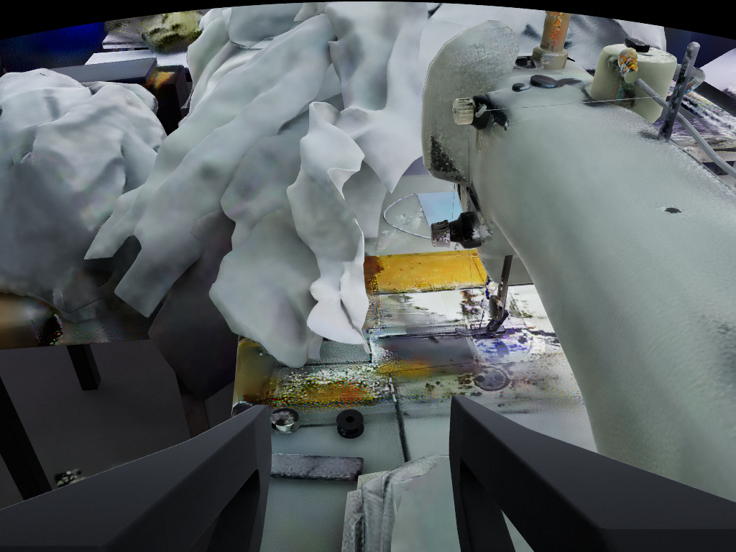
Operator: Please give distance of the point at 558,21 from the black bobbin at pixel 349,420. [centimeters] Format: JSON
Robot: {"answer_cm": 27.7}
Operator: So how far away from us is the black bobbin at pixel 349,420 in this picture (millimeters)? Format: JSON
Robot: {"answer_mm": 423}
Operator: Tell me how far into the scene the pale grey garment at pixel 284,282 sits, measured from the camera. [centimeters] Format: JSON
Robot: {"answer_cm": 51.2}
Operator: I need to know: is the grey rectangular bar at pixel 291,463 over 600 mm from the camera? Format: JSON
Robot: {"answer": false}
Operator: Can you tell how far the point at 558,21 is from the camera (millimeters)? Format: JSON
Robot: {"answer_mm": 359}
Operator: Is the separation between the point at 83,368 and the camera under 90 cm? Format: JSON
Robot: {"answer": false}
